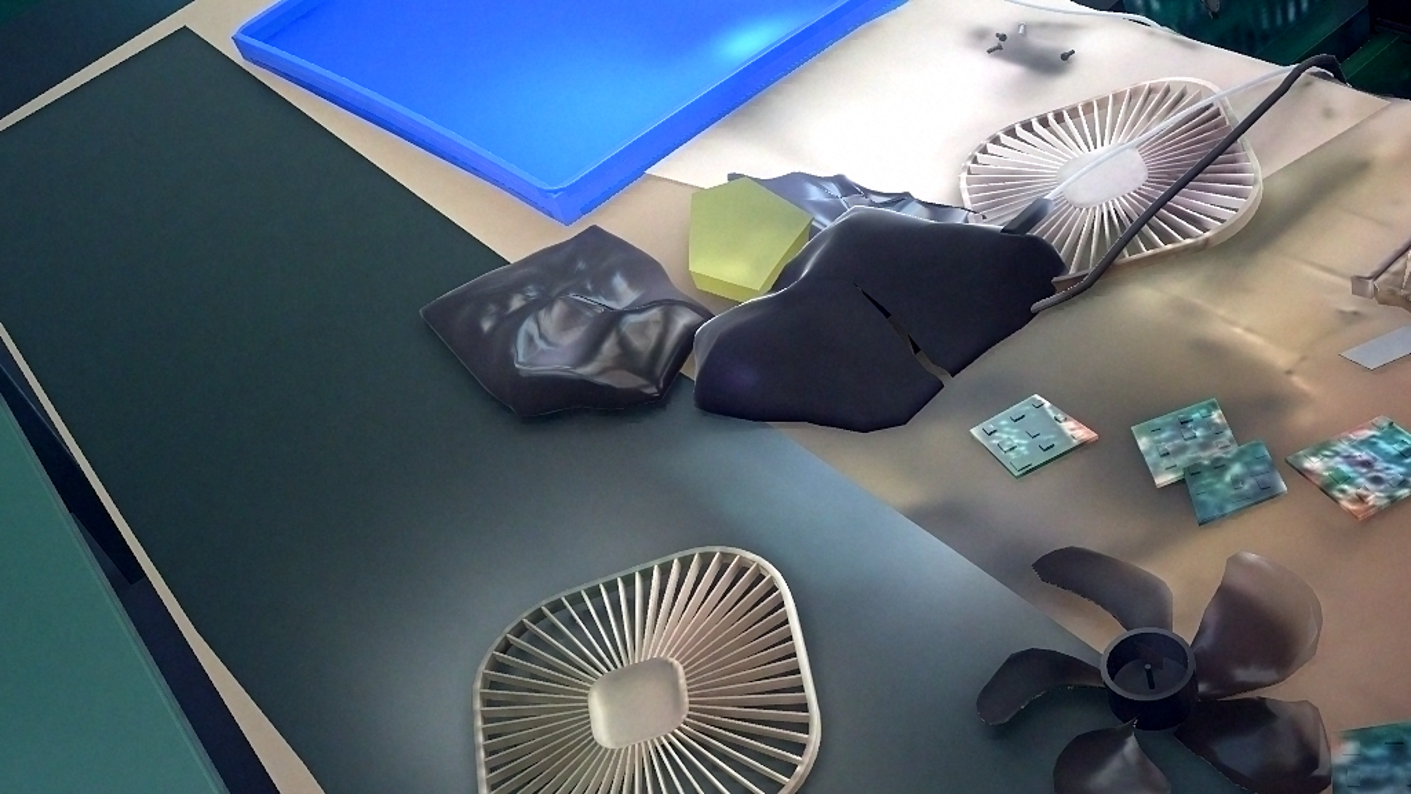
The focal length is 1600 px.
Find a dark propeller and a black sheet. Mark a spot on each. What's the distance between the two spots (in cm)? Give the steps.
Dark propeller: pixel (1232, 647), depth ≈ 63.0 cm
Black sheet: pixel (952, 277), depth ≈ 82.8 cm
Gap in the image plane ≈ 17.8 cm
Depth gap = 82.8 − 63.0 = 19.8 cm
Distance = √(gap in the image plane² + depth gap²) = √(17.8² + 19.8²) = 26.6 cm
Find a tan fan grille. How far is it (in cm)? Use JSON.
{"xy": [673, 659], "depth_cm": 71.4}
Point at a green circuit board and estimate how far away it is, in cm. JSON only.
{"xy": [1036, 434], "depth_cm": 75.8}
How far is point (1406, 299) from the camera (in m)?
0.740
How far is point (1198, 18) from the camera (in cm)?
139.6
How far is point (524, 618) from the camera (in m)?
0.760
